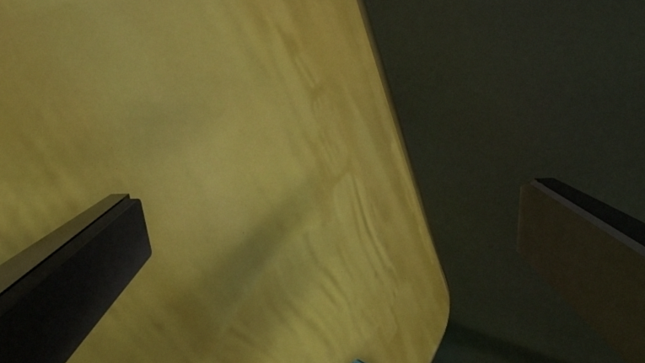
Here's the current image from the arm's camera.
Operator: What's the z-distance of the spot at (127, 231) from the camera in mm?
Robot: 70
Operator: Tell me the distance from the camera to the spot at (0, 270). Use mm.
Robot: 50
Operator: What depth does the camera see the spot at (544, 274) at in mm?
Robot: 70
